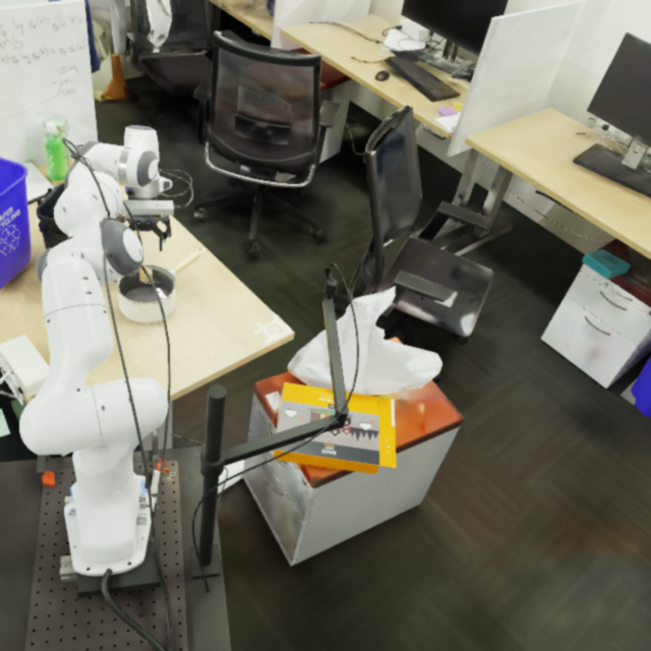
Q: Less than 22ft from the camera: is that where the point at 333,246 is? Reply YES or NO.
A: YES
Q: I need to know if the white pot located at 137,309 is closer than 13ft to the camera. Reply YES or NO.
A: YES
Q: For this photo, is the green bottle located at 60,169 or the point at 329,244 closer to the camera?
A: the green bottle located at 60,169
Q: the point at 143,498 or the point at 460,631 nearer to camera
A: the point at 143,498
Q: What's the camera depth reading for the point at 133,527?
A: around 4.4ft
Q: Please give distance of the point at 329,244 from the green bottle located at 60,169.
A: around 5.2ft
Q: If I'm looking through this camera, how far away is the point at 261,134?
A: around 10.1ft
